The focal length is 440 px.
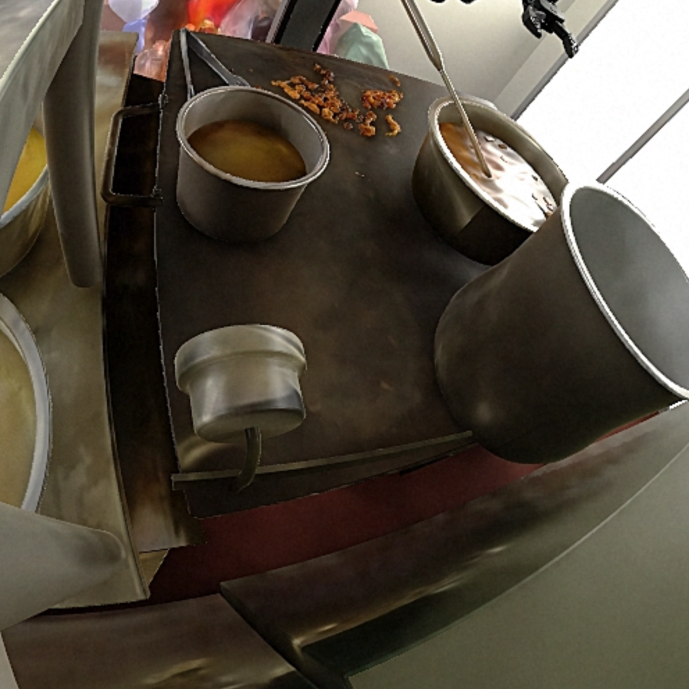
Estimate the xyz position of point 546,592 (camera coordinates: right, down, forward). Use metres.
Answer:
(0.179, 0.246, 0.340)

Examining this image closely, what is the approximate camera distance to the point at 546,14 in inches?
26.89

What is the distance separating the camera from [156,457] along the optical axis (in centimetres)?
38.0

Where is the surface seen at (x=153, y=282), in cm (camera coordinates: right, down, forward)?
(-21.5, -6.2, 45.3)

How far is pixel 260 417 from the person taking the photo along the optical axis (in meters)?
0.260

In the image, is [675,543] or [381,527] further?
[381,527]

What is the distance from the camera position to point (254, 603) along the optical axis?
2.092ft

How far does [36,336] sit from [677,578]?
2.542 ft

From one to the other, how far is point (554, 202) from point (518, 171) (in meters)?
0.078

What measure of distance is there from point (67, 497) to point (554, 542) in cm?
48.2

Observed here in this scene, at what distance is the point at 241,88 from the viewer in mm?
406

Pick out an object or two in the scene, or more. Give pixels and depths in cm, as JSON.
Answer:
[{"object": "steel pot", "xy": [610, 288], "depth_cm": 45.9}, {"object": "steel ladle", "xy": [413, 14], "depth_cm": 51.1}, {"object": "small metal pot", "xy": [254, 191], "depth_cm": 36.7}, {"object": "temperature gauge", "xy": [236, 366], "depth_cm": 25.8}]

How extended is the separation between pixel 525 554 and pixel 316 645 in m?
0.246

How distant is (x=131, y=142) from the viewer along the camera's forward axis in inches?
20.34

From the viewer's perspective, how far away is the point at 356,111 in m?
0.630

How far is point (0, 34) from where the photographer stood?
0.315ft

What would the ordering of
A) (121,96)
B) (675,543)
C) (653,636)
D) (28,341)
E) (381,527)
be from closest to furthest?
(28,341) < (653,636) < (675,543) < (121,96) < (381,527)

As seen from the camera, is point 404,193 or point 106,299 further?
point 404,193
